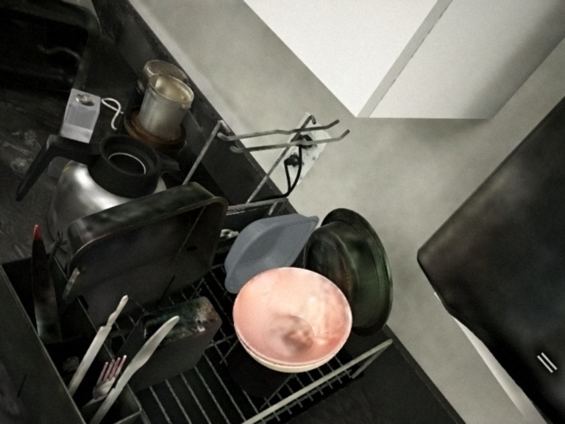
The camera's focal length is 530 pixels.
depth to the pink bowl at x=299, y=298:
73 cm
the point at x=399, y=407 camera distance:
85 cm
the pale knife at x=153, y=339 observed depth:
48 cm
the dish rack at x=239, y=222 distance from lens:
83 cm
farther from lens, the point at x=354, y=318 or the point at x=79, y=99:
The point at x=79, y=99
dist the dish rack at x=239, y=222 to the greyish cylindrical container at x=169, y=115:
21 cm
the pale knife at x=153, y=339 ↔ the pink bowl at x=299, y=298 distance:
28 cm
